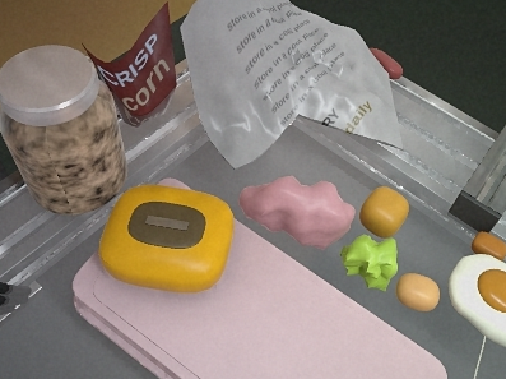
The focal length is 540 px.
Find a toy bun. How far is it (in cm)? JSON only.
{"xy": [425, 296], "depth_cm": 31.6}
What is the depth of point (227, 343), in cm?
27.5
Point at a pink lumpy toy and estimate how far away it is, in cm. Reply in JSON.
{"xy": [283, 200], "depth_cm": 31.8}
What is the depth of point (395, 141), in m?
0.393
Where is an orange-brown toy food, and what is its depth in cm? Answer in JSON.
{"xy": [380, 206], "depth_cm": 34.3}
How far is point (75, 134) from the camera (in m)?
0.290
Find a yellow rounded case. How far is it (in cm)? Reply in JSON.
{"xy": [168, 234], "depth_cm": 28.0}
